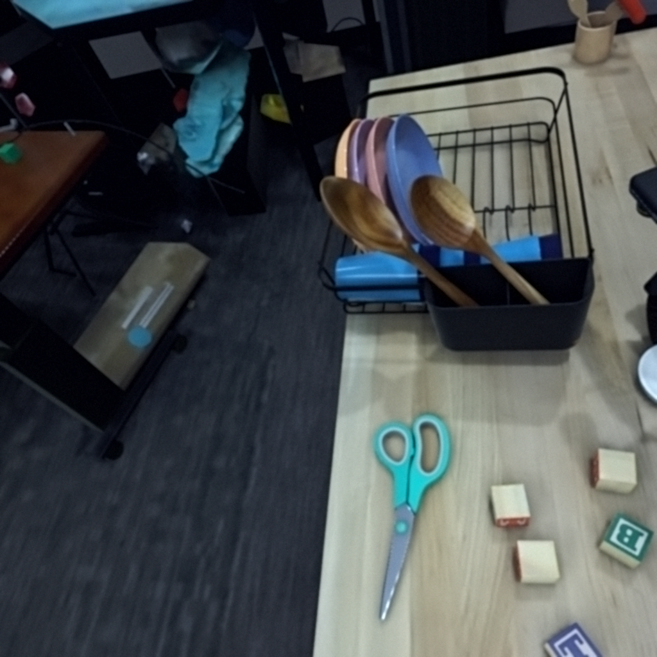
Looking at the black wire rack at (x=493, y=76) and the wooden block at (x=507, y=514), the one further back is the black wire rack.
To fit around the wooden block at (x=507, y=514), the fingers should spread 3.0 cm.
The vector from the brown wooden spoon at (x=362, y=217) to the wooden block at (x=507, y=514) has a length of 31.1 cm.
